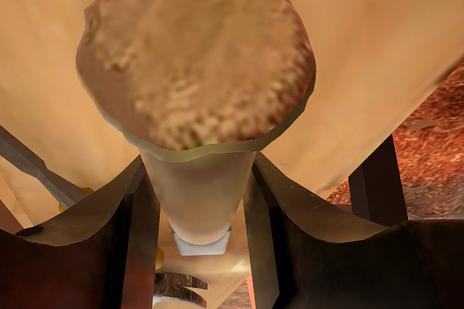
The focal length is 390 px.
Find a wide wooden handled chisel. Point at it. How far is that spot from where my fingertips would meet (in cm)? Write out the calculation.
Where the fingertips would meet: at (198, 144), depth: about 14.2 cm
Wide wooden handled chisel: at (176, 94), depth: about 6.4 cm
Ahead = object depth - fingertip depth = 6.4 - 14.2 = -7.8 cm
Right of the fingertips: about -0.3 cm
Down from the fingertips: about -0.1 cm
Total distance = sqrt(ahead^2 + right^2 + down^2) = sqrt((-7.8)^2 + (-0.3)^2 + (-0.1)^2) = 7.8 cm
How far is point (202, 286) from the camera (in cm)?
39.3
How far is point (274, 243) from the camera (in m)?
0.086
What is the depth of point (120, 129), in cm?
6.8
